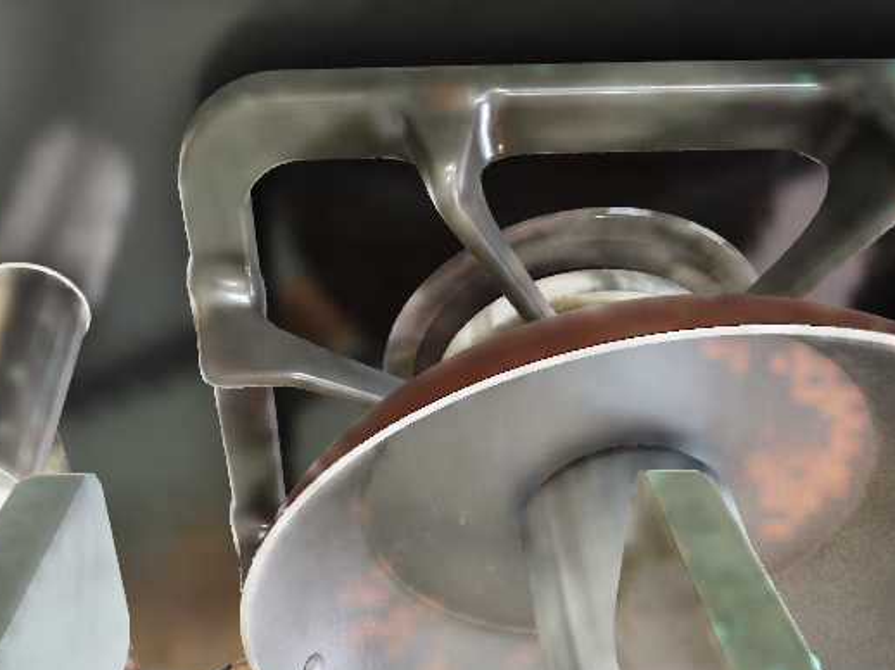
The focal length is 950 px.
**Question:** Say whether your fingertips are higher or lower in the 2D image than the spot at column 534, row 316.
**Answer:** In the 2D image, the fingertips appear lower than the spot at column 534, row 316.

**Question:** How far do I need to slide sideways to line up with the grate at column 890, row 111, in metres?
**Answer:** It comes to 0.113 metres to the right.

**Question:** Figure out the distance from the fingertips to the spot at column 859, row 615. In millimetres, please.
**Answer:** The fingertips are 247 millimetres from the spot at column 859, row 615.

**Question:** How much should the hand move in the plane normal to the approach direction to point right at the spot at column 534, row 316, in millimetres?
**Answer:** The sideways and vertical offset from the gripper's axis to the spot at column 534, row 316 is 36 millimetres to the right and 34 millimetres down.

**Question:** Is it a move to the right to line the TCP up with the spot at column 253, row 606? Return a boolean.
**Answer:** false

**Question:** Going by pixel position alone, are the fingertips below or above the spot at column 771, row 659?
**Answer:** The fingertips appear above the spot at column 771, row 659 in the photo.

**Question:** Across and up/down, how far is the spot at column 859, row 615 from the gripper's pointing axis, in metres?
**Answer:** The in-plane displacement from the gripper axis to the spot at column 859, row 615 amounts to 0.142 metres to the right and 0.139 metres down.

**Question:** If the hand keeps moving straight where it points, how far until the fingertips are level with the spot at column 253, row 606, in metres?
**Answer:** 0.104 metres forward.

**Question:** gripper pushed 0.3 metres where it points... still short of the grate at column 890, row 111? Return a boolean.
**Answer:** false

